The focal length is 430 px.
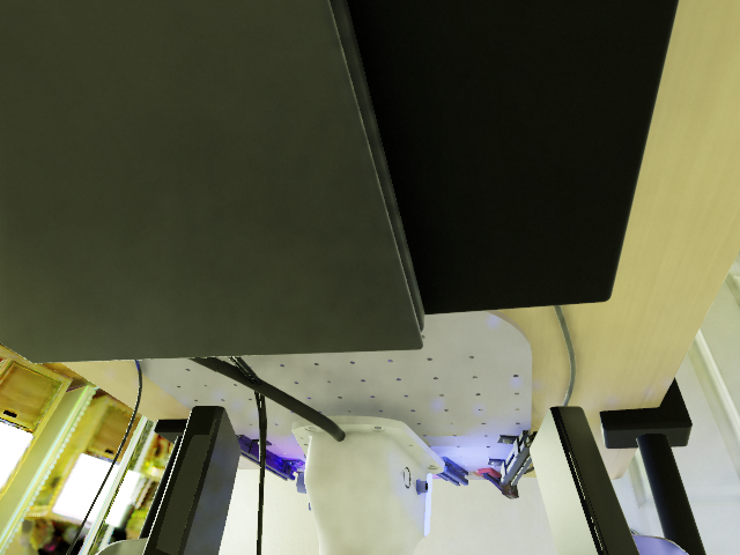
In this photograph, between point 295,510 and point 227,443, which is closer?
point 227,443

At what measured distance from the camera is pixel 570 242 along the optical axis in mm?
167

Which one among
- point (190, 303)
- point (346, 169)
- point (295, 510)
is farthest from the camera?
point (295, 510)

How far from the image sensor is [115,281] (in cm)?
17.9

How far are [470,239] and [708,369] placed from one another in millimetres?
1246

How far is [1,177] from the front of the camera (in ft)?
0.461

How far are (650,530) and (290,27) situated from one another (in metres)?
1.231

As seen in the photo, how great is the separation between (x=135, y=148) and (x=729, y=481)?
126.0 cm

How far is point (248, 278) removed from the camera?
16.8 centimetres

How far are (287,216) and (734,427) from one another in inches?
49.70

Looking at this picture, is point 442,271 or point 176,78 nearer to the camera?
point 176,78

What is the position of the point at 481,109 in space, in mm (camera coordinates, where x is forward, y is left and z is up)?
(130, -33, 50)

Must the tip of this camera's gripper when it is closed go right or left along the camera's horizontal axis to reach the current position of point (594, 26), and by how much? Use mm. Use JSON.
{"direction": "right", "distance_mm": 53}

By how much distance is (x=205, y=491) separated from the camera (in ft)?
0.292

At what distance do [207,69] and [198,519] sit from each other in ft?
0.330

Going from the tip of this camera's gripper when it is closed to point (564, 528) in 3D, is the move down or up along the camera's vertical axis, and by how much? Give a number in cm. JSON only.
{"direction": "down", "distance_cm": 2.3}

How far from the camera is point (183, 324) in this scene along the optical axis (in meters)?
0.199

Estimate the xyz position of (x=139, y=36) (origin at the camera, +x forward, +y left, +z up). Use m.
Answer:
(0.101, 0.054, 0.056)

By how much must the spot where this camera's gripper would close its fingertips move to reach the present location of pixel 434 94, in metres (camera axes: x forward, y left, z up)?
(0.012, -0.015, 0.085)

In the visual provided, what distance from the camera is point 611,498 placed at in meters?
0.085

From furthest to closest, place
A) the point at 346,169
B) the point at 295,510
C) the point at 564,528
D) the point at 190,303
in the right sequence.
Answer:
the point at 295,510, the point at 190,303, the point at 346,169, the point at 564,528

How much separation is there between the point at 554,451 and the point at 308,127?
0.327 ft

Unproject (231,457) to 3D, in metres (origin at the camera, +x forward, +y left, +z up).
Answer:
(0.106, 0.034, -0.044)

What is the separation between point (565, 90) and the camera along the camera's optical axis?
123 millimetres

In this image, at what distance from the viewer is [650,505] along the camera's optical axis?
0.984 metres

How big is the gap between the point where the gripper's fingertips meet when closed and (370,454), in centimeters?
39.5

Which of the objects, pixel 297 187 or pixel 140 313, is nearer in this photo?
pixel 297 187
